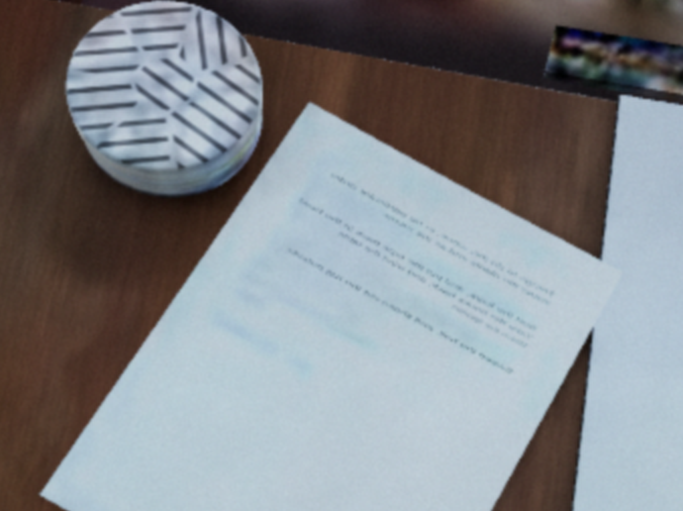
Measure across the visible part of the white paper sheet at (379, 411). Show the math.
Physical span: about 21.4 cm
Opposite edges: (175, 298), (506, 482)
Span in pixels = sqrt((506 - 175)^2 + (482 - 298)^2) = 379 px
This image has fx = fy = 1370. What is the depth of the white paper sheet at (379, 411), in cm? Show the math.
Depth = focal length * physical span / span in pixels = 1370 * 21.4 / 379 = 77.4 cm
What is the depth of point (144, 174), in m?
0.757
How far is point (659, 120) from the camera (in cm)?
84.3
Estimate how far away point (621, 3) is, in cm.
108.0
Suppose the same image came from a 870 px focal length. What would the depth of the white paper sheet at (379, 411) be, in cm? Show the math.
Depth = focal length * physical span / span in pixels = 870 * 21.4 / 379 = 49.1 cm
